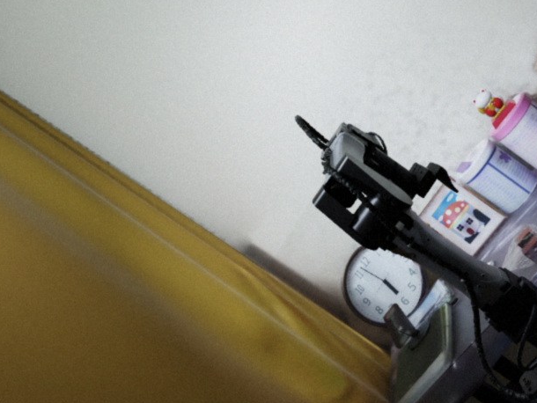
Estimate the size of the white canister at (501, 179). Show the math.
Physical size ≈ 14.2 cm
Opposite edges: (483, 166), (526, 197)
Size in the image = √((526 − 483)² + (197 − 166)²) = 53 px
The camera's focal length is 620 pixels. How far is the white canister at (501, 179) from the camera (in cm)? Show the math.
Depth = focal length × physical size / size in the image = 620 × 14.2 / 53 = 166.1 cm
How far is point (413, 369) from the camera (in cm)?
154.0
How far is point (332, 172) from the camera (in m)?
0.910
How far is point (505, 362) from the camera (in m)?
1.902
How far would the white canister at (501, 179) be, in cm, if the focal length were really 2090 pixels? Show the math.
Depth = focal length × physical size / size in the image = 2090 × 14.2 / 53 = 560.0 cm
